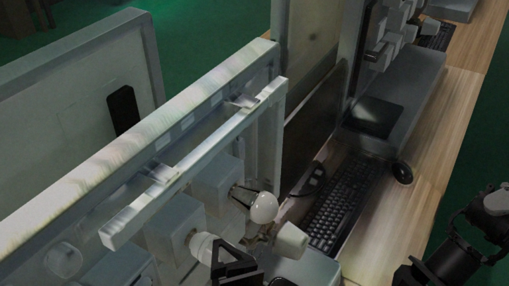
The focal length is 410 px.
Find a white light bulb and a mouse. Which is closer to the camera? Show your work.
White light bulb: pixel (203, 247), depth ≈ 63.6 cm
Mouse: pixel (398, 171), depth ≈ 143.8 cm
Depths: 63.6 < 143.8
Closer: white light bulb
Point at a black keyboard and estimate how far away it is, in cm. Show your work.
Pixel: (327, 239)
Endpoints: (320, 193), (359, 216)
Size in the image = sqrt((359 - 320)^2 + (216 - 193)^2) = 45 px
Actual size ≈ 14.7 cm
Depth = focal length * actual size / size in the image = 410 * 14.7 / 45 = 133.9 cm
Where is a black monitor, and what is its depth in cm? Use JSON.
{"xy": [319, 108], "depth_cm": 128.2}
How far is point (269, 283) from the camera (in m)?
1.04
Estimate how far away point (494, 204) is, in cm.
55.1
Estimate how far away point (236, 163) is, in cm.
74.2
